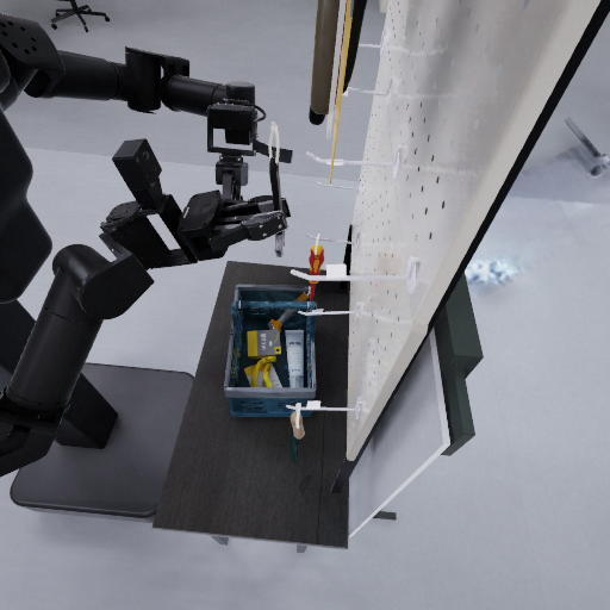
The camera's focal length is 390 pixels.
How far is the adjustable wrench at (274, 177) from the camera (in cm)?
46.9
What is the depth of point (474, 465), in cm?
173.7
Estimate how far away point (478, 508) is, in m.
1.632
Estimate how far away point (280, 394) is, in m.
0.841
